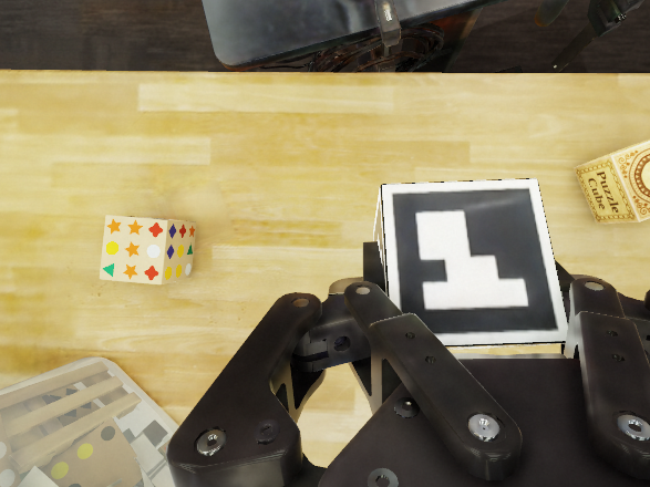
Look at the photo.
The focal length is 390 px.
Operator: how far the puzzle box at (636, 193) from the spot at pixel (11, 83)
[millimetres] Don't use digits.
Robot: Six hundred five millimetres.
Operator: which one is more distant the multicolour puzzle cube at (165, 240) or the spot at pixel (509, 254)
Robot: The multicolour puzzle cube at (165, 240).
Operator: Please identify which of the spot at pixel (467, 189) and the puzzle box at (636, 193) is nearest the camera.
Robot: The spot at pixel (467, 189).
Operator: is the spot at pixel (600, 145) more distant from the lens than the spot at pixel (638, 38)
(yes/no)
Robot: No.
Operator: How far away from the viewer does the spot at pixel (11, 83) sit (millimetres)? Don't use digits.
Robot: Four hundred twenty-five millimetres.
